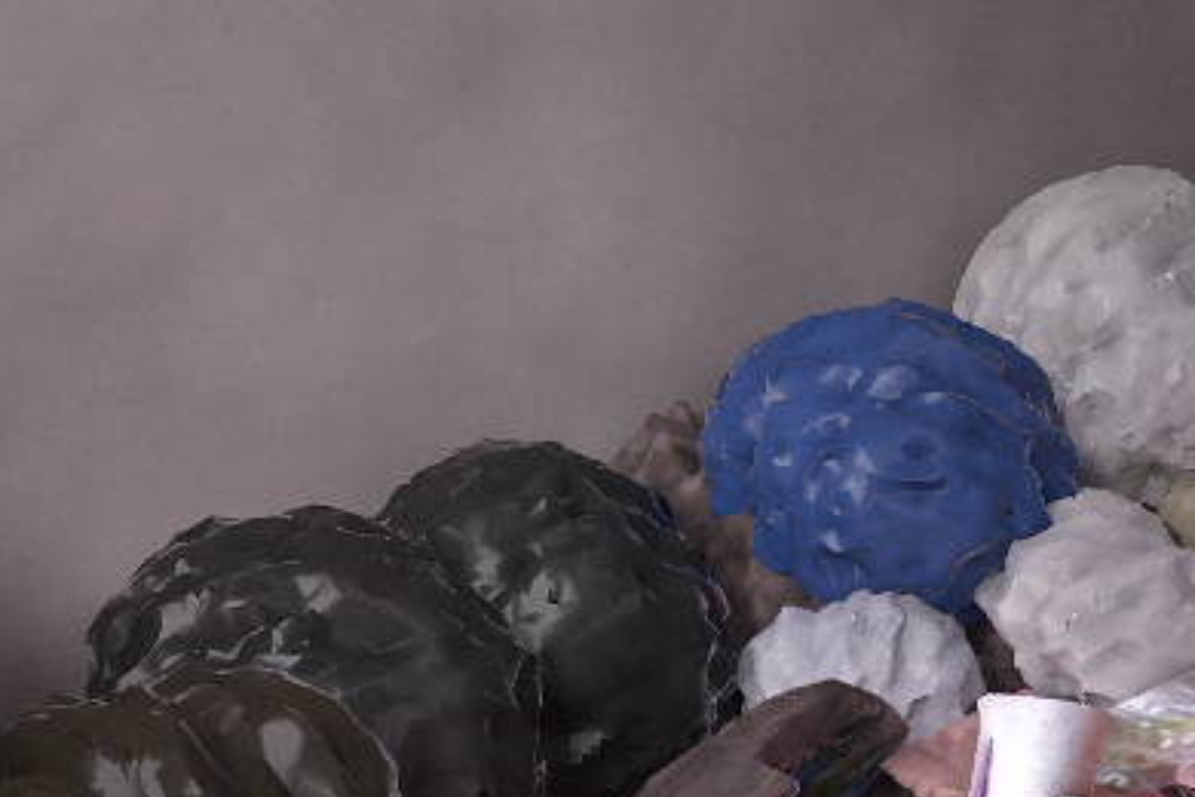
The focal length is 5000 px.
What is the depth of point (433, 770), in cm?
386.8
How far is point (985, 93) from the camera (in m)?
4.507
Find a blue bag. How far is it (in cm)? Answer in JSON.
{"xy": [844, 482], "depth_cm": 413.8}
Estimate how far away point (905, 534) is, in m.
4.136
